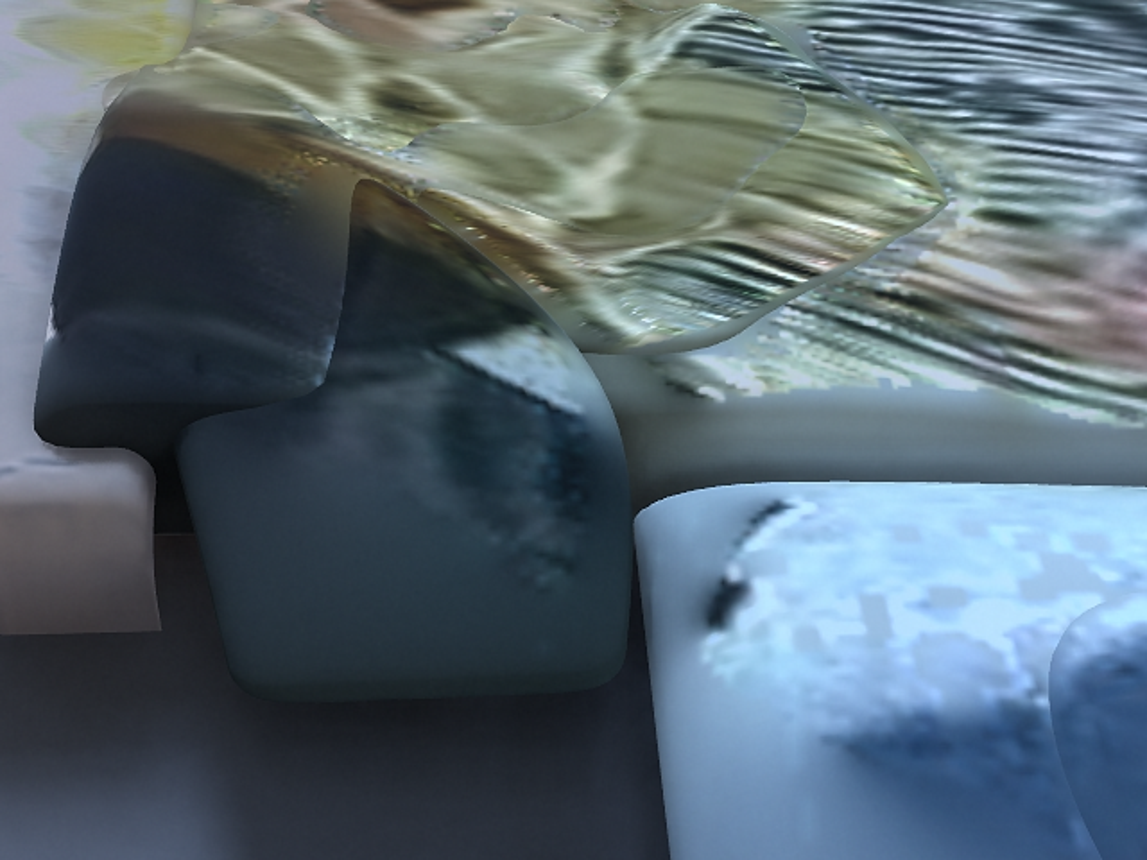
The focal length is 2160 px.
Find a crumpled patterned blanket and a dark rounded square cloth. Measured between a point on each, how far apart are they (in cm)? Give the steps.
Crumpled patterned blanket: pixel (803, 194), depth ~ 75.5 cm
Dark rounded square cloth: pixel (441, 429), depth ~ 66.7 cm
Gap in the image plane ~ 14.6 cm
Depth gap = 75.5 - 66.7 = 8.8 cm
Distance = sqrt(gap in the image plane**2 + depth gap**2) = sqrt(14.6**2 + 8.8**2) = 17.0 cm
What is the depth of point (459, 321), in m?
0.702
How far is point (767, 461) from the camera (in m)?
0.698
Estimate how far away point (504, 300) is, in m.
0.710
